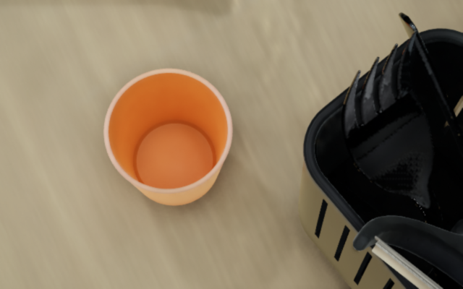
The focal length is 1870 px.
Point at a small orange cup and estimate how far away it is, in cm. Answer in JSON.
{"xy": [175, 155], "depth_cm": 63.7}
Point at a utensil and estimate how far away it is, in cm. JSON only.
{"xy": [432, 75], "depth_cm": 53.1}
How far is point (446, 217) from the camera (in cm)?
63.3
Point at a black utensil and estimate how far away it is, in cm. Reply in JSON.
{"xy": [422, 243], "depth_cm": 52.6}
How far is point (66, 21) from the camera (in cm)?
64.9
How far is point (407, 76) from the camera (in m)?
0.540
